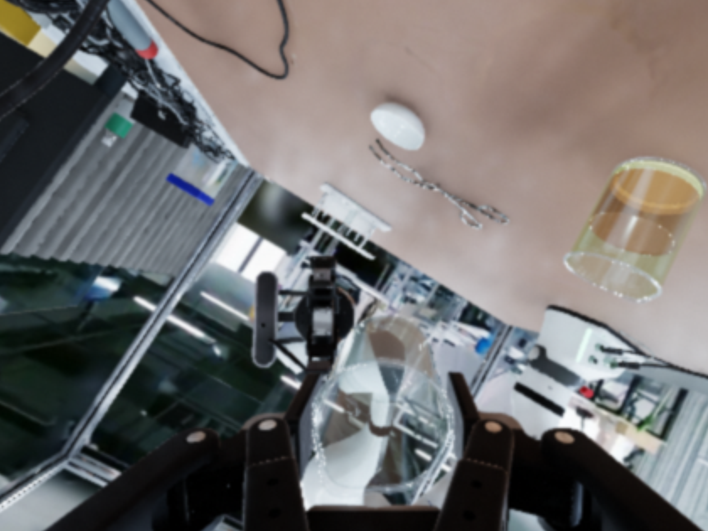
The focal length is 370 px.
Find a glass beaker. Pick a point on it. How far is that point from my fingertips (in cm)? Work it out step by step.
Where the fingertips would meet: pixel (384, 392), depth ~ 15.8 cm
Glass beaker: pixel (648, 248), depth ~ 26.5 cm
Forward = object depth - fingertip depth = 26.5 - 15.8 = 10.7 cm
Right of the fingertips ~ 18.8 cm
Down from the fingertips ~ -6.6 cm
Total distance = sqrt(forward**2 + right**2 + down**2) = sqrt(10.7**2 + 18.8**2 + (-6.6)**2) = 22.6 cm
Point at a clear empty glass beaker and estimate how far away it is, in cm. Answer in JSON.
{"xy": [395, 400], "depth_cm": 20.1}
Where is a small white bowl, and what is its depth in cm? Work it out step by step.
Location: (402, 132)
Edges: (374, 108), (423, 140)
Size in pixels = sqrt((423 - 374)**2 + (140 - 108)**2) = 59 px
Actual size ~ 6.9 cm
Distance = focal length * actual size / size in pixels = 370 * 6.9 / 59 = 43.3 cm
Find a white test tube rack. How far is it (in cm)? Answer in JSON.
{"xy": [339, 204], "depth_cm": 98.4}
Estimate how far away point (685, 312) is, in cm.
51.2
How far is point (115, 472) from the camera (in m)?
1.283
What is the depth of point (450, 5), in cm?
26.2
